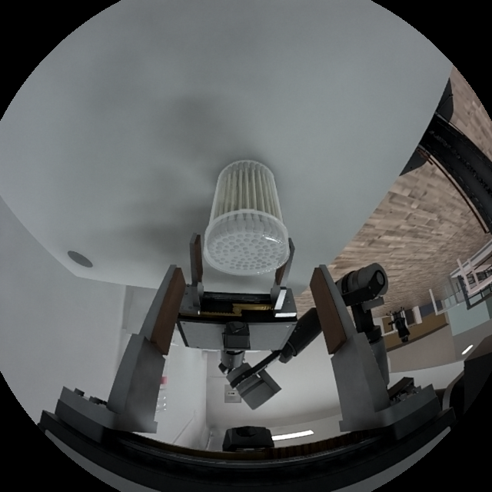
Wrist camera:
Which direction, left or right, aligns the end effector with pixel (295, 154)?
right
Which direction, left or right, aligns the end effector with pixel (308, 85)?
right
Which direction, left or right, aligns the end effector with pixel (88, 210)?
left
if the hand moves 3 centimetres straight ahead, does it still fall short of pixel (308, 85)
yes
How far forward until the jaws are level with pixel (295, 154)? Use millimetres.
84 millimetres
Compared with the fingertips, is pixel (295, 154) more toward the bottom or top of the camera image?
top
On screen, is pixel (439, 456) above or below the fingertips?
below
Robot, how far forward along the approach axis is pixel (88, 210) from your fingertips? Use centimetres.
10.1 centimetres
